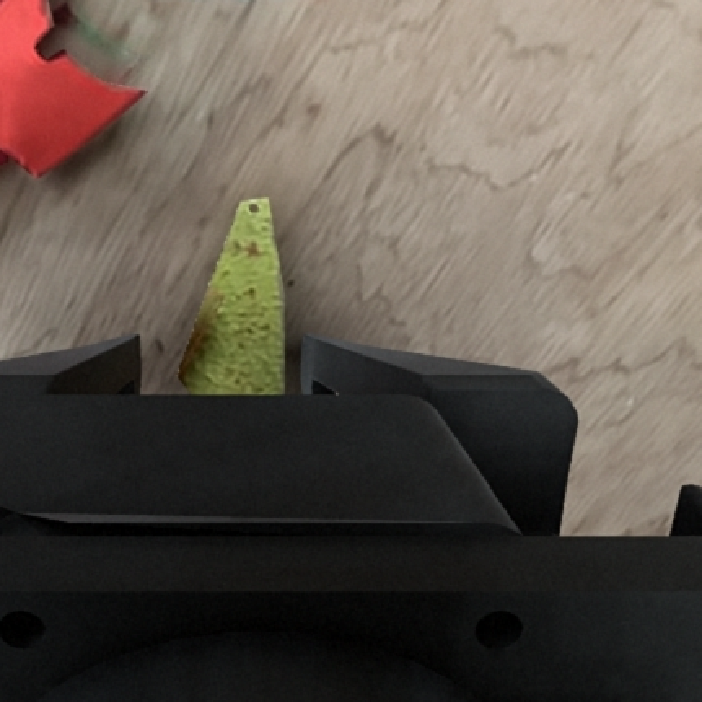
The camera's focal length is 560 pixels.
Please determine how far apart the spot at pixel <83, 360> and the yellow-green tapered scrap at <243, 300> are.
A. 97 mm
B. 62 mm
B
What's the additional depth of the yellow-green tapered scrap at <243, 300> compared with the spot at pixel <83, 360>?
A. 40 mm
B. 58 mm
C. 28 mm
B
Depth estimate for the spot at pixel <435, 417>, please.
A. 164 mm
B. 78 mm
B
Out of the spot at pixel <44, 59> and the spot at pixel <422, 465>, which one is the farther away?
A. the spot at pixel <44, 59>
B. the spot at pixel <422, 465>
A
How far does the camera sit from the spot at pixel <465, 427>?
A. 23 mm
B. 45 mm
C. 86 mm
C
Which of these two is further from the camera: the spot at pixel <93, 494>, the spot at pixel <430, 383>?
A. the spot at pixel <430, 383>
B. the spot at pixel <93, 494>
A
